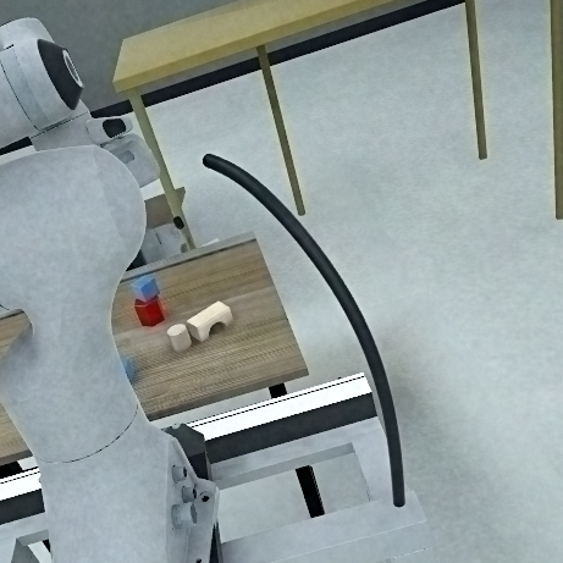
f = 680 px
Input: How far is the wooden bridge block at (215, 315) from me, looking through this camera?
Output: 984 millimetres.
Input: Is the point at (222, 346) or is the point at (166, 453) the farther one from the camera?
Output: The point at (222, 346).
Input: How far from the camera would you say the point at (83, 236) is?
Output: 490 millimetres.
Input: Between the point at (264, 279) and the point at (44, 461), what's closest to the camera?
Output: The point at (44, 461).
Input: which one closer to camera, the point at (10, 32) or the point at (76, 325)?
Output: The point at (76, 325).
